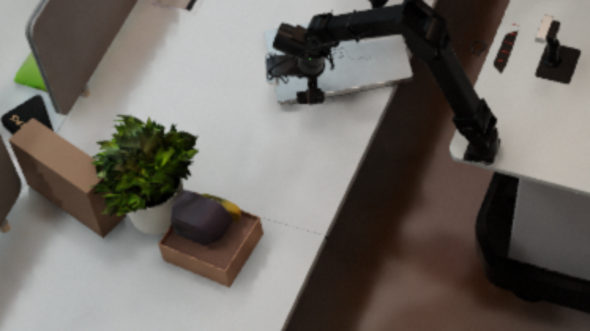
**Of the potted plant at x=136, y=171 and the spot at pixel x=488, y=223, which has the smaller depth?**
the potted plant at x=136, y=171

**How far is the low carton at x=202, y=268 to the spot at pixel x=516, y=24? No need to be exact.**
1.0 metres

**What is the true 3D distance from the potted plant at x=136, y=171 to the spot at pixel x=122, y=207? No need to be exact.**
0.1 metres

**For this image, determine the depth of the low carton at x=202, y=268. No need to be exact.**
3.0 metres

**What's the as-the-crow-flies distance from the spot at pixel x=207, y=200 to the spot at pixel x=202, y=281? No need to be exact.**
0.2 metres

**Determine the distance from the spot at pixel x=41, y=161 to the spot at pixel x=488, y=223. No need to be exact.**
1.3 metres

